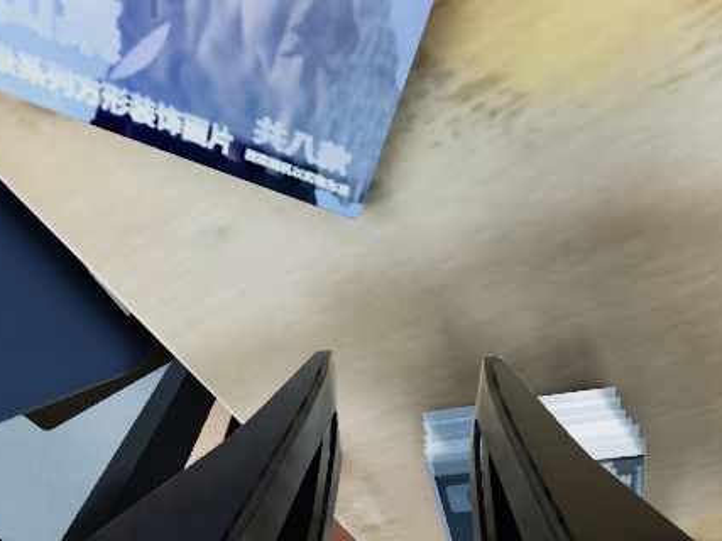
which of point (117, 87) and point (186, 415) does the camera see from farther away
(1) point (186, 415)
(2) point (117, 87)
1

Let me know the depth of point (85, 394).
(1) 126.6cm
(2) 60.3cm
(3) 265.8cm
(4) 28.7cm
1

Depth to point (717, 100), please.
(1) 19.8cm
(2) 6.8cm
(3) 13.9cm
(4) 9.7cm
3

